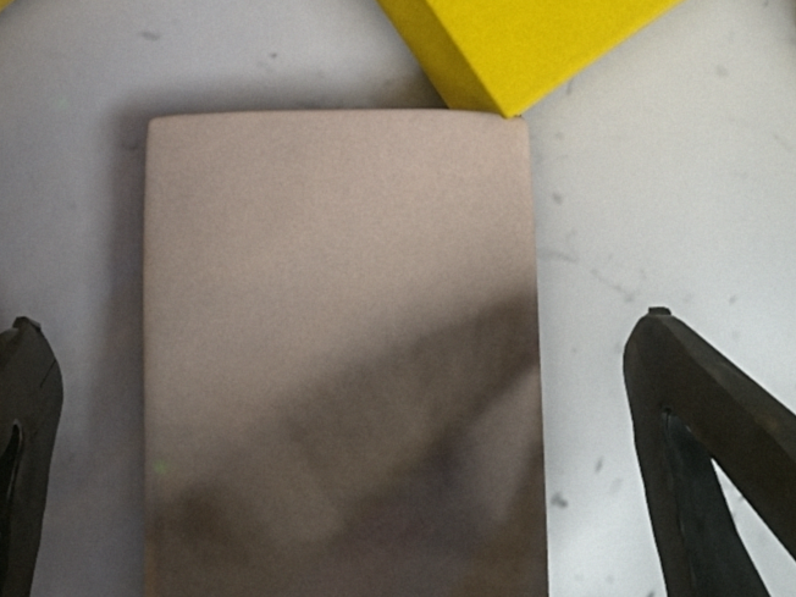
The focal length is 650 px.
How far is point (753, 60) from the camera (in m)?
0.145
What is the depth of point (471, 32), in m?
0.113
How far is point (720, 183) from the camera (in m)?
0.144
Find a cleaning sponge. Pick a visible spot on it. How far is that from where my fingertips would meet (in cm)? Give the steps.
Where the fingertips would meet: at (343, 343), depth ≈ 10.3 cm
Cleaning sponge: at (300, 233), depth ≈ 11.4 cm
Forward = object depth - fingertip depth = 11.4 - 10.3 = 1.1 cm
Right of the fingertips ≈ -0.8 cm
Down from the fingertips ≈ -1.7 cm
Straight-line distance = √(forward² + right² + down²) = √(1.1² + (-0.8)² + (-1.7)²) = 2.2 cm
